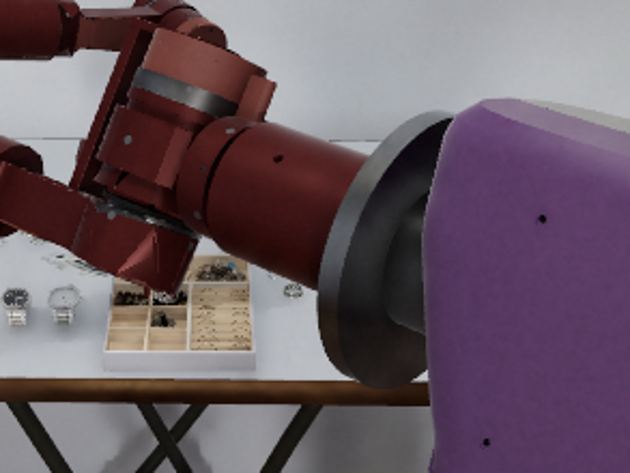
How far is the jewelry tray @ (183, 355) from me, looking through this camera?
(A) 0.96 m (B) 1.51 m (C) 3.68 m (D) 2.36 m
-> B
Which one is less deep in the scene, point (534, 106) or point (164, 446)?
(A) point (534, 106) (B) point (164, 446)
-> A
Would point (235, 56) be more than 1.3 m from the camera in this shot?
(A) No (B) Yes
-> A
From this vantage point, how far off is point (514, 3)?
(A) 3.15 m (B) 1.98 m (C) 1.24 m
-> B
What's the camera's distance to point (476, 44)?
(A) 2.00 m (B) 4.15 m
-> A
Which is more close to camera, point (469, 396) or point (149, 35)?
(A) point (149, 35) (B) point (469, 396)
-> B
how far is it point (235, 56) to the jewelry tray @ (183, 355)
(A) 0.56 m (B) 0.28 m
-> A
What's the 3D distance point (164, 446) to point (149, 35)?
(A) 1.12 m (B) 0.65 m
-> A
